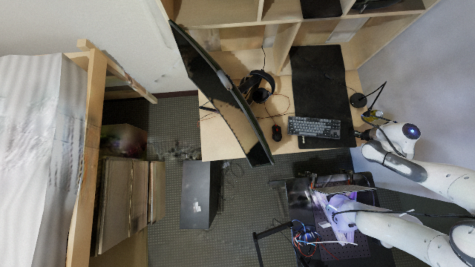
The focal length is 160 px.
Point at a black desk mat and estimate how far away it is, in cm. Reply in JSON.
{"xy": [308, 92], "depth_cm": 119.8}
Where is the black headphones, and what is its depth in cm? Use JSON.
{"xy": [264, 94], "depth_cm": 100.5}
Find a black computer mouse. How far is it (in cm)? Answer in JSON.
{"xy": [277, 131], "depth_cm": 111.0}
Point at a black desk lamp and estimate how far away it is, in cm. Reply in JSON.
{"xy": [359, 100], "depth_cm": 116.1}
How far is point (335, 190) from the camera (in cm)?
94.6
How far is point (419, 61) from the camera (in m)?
1.108
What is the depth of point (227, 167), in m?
1.857
